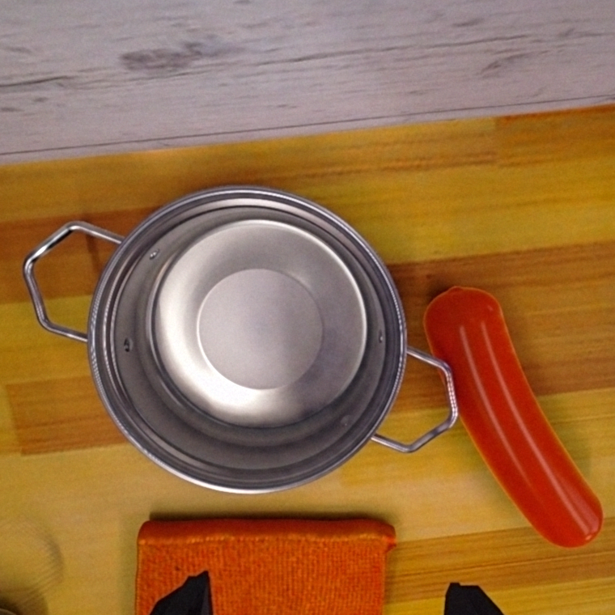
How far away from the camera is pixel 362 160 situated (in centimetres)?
16.1

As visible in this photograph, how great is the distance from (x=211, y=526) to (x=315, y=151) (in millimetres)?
148

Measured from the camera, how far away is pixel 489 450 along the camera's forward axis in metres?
0.15

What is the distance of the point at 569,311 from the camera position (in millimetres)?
168

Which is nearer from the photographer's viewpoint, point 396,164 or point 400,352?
point 400,352

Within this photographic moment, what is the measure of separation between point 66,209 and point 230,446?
0.10 m

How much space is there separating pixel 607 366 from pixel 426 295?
8.0 cm

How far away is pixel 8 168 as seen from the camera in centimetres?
16.3

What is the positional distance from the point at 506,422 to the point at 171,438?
0.11 m

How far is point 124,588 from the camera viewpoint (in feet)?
0.62

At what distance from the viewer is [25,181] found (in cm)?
16.4

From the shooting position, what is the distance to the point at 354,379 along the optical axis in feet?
0.56

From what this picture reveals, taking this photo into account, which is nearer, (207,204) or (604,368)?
(207,204)

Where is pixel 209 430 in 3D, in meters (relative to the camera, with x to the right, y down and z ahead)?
(-0.037, 0.047, 0.171)

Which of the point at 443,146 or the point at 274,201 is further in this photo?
the point at 443,146

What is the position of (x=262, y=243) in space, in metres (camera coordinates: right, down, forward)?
(-0.016, -0.023, 0.164)

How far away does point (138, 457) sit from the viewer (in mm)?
179
